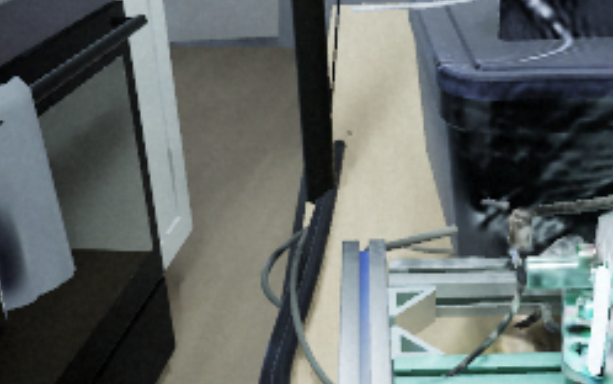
(1) How far off is pixel x=599, y=75 from whoever took this picture? A rough figure will do.
Solution: That's 0.6 m.
(2) What's the z-distance of pixel x=368, y=311 from the camera? A rough figure will do.
Solution: Somewhere near 0.7 m.
(3) What depth does the camera see pixel x=114, y=308 at? A rough figure will do.
Solution: 1.6 m.
(4) depth of pixel x=121, y=372
A rough figure will do.
Solution: The camera is 1.6 m from pixel x=121, y=372.
(5) dist pixel x=397, y=107 to pixel x=114, y=308? A rough figure will do.
Solution: Roughly 0.7 m.
(6) Camera-to-pixel x=397, y=107 range? A rough figure will do.
Solution: About 1.1 m from the camera.
(7) Estimate depth: pixel x=107, y=107. A rough figure will do.
Solution: Approximately 1.5 m.
(8) distance camera pixel x=242, y=370
A rough figure will do.
Solution: Roughly 1.8 m from the viewpoint.
